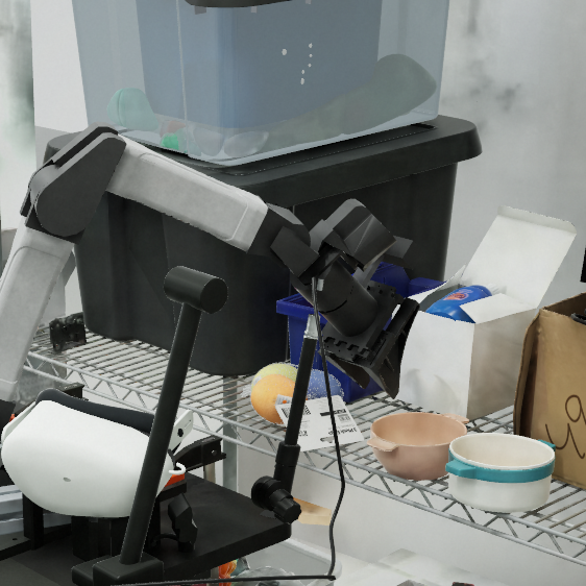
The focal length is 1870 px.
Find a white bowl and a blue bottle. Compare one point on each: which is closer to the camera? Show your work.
White bowl: pixel (495, 474), depth ≈ 215.6 cm
Blue bottle: pixel (449, 311), depth ≈ 245.8 cm
Depths: 215.6 < 245.8
Answer: white bowl
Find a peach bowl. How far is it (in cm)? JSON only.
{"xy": [420, 435], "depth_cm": 236.7}
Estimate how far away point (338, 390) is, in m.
2.452
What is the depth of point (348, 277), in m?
2.136
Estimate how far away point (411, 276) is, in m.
2.838
